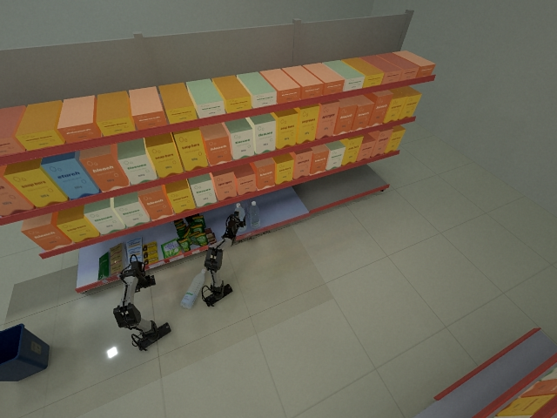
The camera depth at the green dish cream packet @ (174,250) is 1.88 m.
The estimated depth of the surface at (82,328) from the camera is 1.64 m.
The distance between the lens and the water bottle @ (191,296) is 1.72 m.
The vector from the water bottle @ (191,296) to the surface at (496,410) has a length of 1.67 m.
In camera coordinates, the surface at (447,214) has a depth of 2.37 m.
